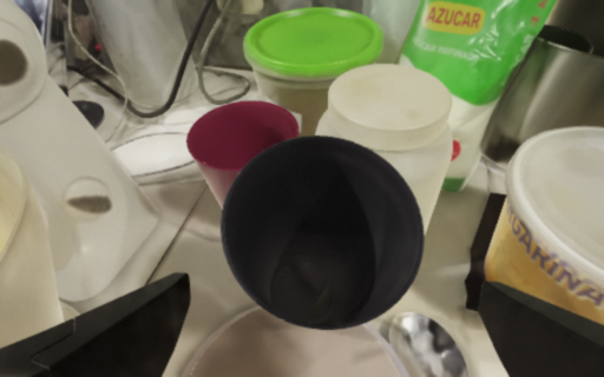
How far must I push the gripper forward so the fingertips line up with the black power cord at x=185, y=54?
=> ~355 mm
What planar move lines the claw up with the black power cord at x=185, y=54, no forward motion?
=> left: 155 mm / up: 103 mm
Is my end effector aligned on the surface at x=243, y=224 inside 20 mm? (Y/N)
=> N
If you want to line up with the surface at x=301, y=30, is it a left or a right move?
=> left
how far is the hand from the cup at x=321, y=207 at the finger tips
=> ~99 mm
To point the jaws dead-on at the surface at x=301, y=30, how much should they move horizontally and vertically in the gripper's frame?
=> left: 17 mm / up: 124 mm
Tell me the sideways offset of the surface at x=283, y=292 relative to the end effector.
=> left: 26 mm
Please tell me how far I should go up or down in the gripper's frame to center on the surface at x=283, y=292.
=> down: 83 mm
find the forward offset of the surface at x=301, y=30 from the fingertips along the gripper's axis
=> ~317 mm
